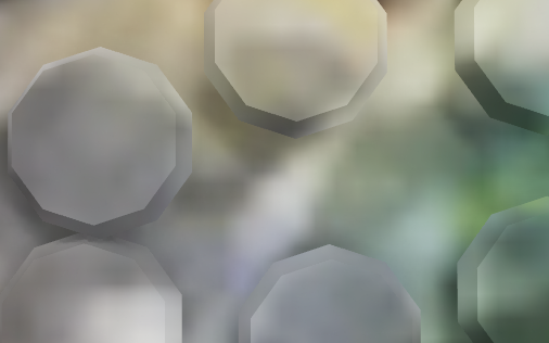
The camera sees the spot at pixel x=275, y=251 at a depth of 7.5 cm.
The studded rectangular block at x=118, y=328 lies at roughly 6.9 cm from the camera.
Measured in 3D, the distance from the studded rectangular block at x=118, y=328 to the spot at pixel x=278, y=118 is 1.9 cm.
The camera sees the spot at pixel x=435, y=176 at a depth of 7.5 cm.
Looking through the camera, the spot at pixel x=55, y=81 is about 6.9 cm away.
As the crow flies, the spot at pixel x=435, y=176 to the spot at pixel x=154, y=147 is 2.2 cm.
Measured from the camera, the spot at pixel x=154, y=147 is 6.9 cm away.
